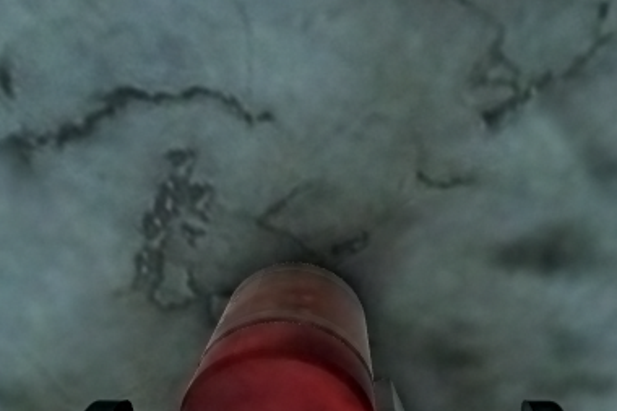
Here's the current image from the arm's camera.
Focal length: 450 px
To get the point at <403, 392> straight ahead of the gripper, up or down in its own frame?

down

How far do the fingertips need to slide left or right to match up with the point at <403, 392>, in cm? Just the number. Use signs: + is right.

2.3

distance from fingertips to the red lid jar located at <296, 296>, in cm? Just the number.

2.7

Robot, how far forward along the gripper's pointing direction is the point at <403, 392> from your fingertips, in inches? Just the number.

1.8

